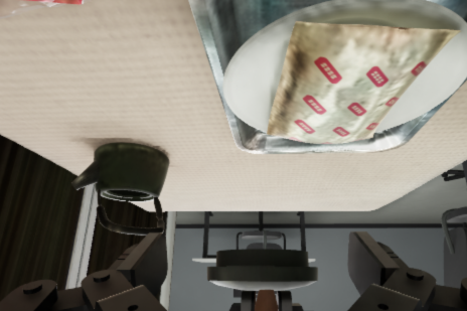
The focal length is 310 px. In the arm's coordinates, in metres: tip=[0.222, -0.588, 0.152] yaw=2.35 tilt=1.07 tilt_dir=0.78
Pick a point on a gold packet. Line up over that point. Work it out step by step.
Gold packet: at (331, 105)
Where the gripper would land: (257, 39)
Offset right in the picture: about 0.055 m
Offset up in the picture: about -0.051 m
Picture right, in the arm's axes = (cos(yaw), sin(yaw)) = (cos(2.35), sin(2.35)) = (-0.703, 0.711)
Picture up, in the arm's axes = (-sin(yaw), cos(yaw)) = (-0.711, -0.703)
Move = offset right * picture right + offset up * picture up = 0.055 * (-0.703, 0.711) + (-0.051) * (-0.711, -0.703) = (-0.002, 0.075) m
Target = tip + move = (0.222, -0.588) + (-0.002, 0.075) = (0.220, -0.513) m
Distance to move = sqrt((-0.002)^2 + 0.075^2) = 0.075 m
Lined up already (within 0.02 m)? 0.075 >= 0.02, so no
